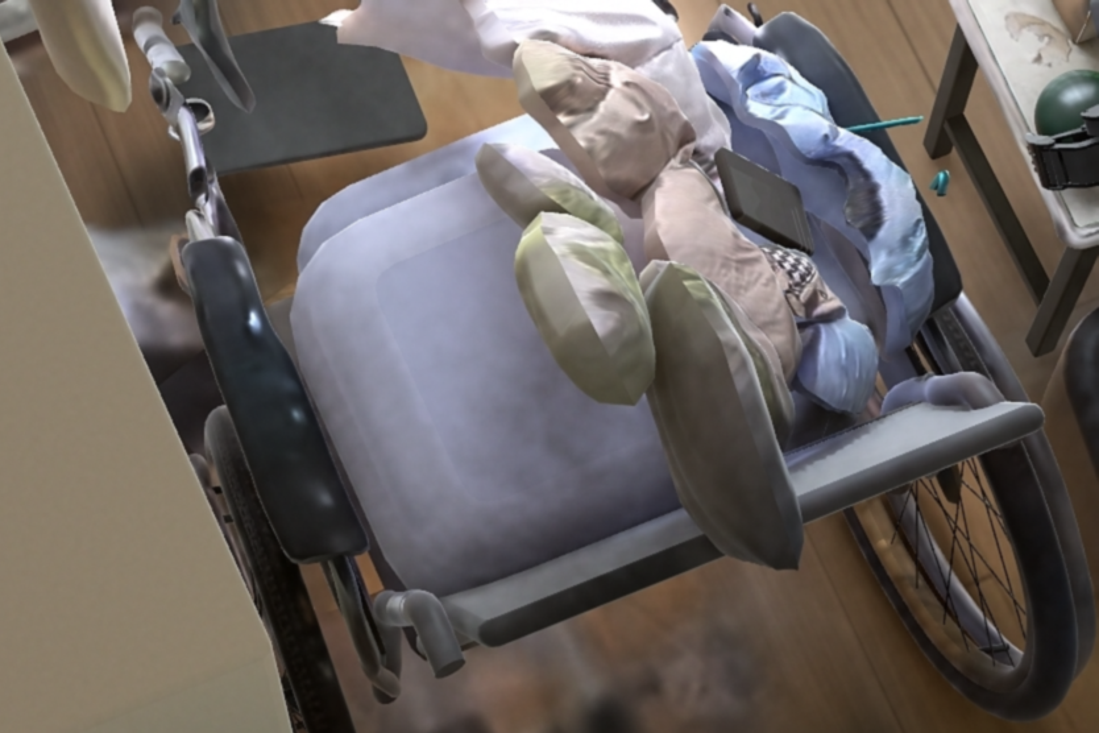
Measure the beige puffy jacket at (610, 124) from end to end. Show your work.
Actual size ≈ 13.5 cm
Edge pixels: (516, 49), (666, 169)
Apparent size = √((666 - 516)² + (169 - 49)²) = 192 px
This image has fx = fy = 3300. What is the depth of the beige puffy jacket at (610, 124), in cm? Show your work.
Distance = focal length · actual size / apparent size = 3300 · 13.5 / 192 = 232.0 cm
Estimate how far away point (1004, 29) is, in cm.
264.9
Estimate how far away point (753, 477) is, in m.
2.01
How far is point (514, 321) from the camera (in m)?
2.34
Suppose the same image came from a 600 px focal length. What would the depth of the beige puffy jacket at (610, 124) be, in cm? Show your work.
Distance = focal length · actual size / apparent size = 600 · 13.5 / 192 = 42.2 cm
